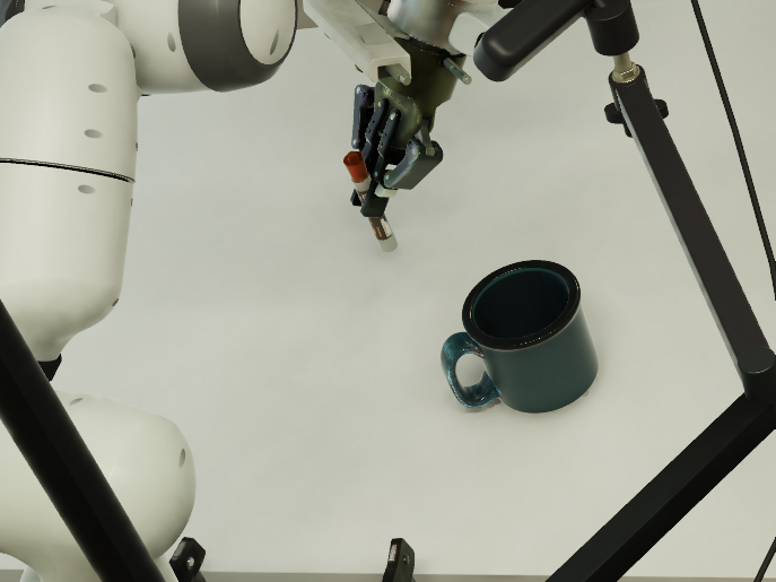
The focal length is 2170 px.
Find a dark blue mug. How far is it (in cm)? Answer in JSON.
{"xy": [531, 344], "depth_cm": 179.9}
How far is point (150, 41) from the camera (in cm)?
142.9
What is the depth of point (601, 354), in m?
1.895
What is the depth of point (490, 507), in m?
1.813
